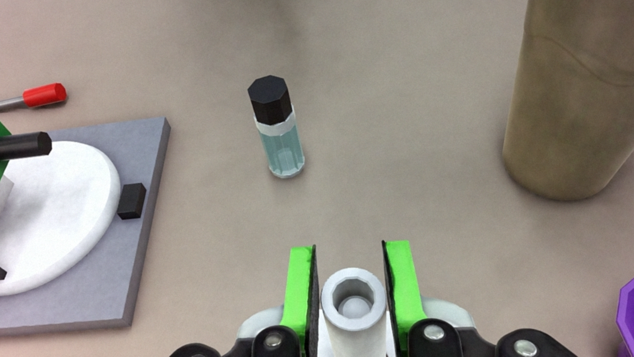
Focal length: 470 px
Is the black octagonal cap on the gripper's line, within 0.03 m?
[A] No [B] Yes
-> A
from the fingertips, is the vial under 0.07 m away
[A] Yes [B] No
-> B
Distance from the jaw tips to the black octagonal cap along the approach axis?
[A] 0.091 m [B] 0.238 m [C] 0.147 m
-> C
